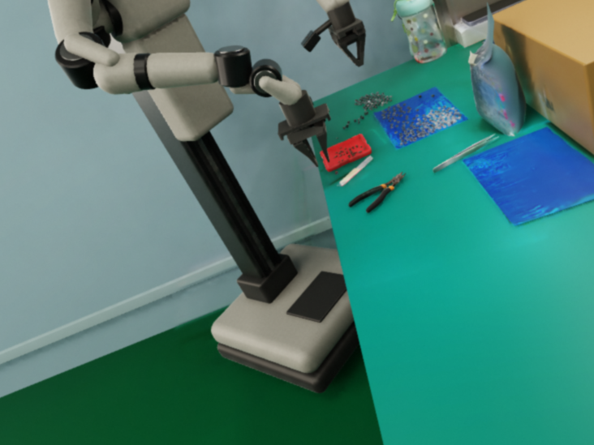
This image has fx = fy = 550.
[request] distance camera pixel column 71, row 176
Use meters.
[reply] 1.964
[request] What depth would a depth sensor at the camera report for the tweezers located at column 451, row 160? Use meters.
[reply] 0.948
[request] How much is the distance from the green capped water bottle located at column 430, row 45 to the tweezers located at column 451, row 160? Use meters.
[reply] 0.561
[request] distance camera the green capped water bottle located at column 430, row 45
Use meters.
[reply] 1.388
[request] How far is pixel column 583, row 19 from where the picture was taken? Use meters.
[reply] 0.837
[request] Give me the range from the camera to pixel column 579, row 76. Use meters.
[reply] 0.740
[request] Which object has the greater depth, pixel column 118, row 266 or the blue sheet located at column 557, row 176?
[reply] pixel column 118, row 266
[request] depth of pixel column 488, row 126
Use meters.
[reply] 1.004
